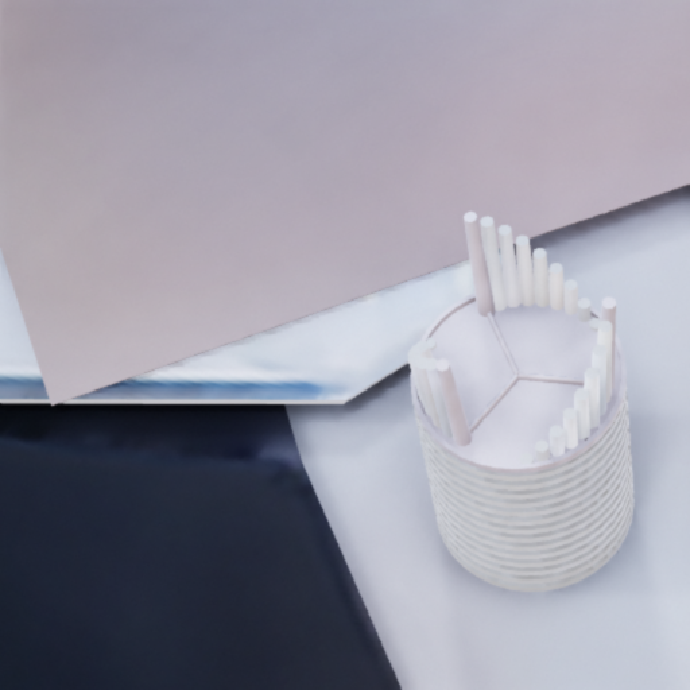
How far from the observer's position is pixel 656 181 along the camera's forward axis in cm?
62.1

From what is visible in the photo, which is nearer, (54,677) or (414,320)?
(54,677)

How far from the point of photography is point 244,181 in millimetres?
634

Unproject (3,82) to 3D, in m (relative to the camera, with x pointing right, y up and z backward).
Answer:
(-0.085, 0.065, -0.659)

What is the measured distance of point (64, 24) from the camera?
66.6 centimetres

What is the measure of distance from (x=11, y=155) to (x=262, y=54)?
67mm

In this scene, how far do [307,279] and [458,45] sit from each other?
0.247ft

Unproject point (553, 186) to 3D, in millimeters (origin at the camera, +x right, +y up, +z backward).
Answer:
(49, 37, -623)

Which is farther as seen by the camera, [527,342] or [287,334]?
[287,334]

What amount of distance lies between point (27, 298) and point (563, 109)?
136mm

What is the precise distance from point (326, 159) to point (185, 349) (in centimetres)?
6.1

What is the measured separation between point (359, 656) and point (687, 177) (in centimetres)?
14.1

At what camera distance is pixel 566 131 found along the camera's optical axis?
631mm

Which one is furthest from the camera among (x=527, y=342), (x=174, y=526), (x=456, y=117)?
(x=456, y=117)

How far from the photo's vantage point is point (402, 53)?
0.649 meters

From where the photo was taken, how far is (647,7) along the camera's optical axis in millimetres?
648

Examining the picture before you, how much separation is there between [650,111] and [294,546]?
0.138 m

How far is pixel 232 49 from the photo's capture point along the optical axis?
656 mm

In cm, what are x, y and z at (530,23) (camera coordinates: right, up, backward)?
(4.5, 7.9, -64.9)

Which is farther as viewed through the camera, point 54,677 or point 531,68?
point 531,68

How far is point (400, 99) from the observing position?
0.641 m

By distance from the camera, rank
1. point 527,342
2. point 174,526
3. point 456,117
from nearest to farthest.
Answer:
point 527,342 < point 174,526 < point 456,117

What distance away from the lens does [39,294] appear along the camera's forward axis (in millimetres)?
624
